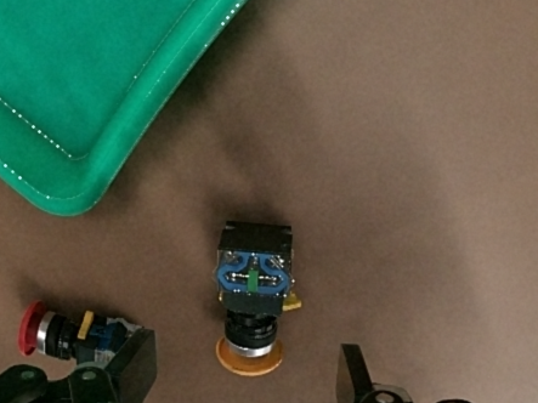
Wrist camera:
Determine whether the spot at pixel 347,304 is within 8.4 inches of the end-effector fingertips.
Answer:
Yes.
